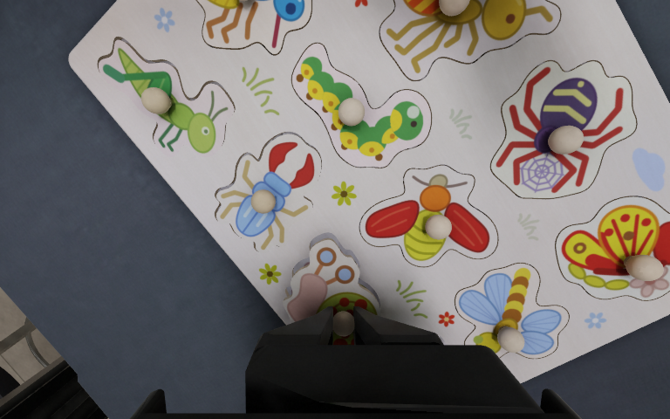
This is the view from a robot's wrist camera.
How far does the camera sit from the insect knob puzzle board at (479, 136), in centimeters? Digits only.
14.2
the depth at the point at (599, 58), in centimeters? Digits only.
12.9
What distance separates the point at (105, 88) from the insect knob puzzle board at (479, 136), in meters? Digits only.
0.195
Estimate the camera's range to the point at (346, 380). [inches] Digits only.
3.0
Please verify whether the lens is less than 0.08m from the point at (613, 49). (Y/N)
N
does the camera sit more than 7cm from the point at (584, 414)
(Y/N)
Y
